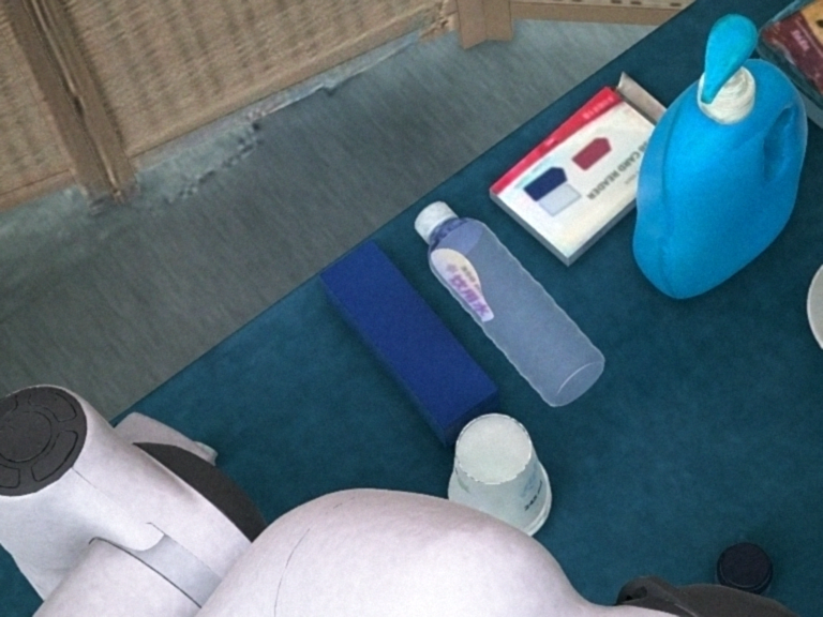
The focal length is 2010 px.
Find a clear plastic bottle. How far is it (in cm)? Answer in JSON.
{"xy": [482, 259], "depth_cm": 151.7}
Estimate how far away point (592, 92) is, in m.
1.637
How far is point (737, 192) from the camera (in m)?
1.435
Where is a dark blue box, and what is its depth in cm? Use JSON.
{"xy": [420, 349], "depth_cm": 150.7}
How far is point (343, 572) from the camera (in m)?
0.835
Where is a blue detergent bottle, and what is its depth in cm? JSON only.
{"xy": [684, 238], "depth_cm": 145.2}
